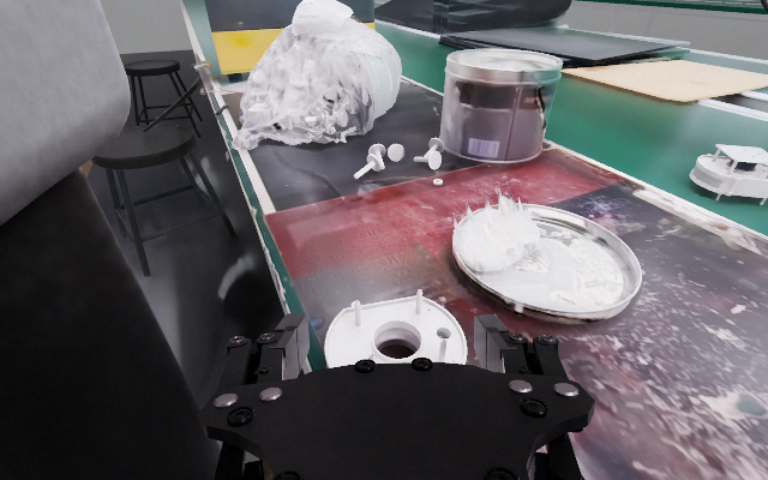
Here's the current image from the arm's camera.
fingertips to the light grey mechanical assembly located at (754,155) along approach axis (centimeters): 23.8
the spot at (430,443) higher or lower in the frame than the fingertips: lower
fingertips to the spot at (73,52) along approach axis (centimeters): 1.6
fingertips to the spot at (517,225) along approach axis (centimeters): 15.1
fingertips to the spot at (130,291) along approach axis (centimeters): 5.7
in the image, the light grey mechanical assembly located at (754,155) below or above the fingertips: above
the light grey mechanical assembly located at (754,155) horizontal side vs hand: right
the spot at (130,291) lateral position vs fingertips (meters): 0.148 to the left
